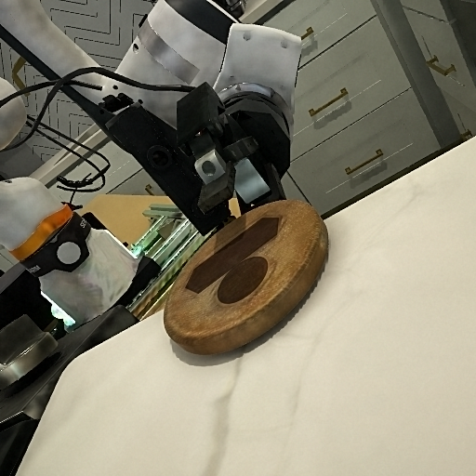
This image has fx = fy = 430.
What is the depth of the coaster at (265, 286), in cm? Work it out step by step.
Real span ≈ 9.4 cm
Opposite edges: (179, 345), (315, 209)
Span in the image = sqrt((315 - 179)^2 + (345 - 209)^2) = 192 px
Depth = focal length * real span / span in the image = 430 * 9.4 / 192 = 21.1 cm
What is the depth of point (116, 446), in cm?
19.3
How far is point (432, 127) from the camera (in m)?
1.58
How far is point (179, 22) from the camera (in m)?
0.41
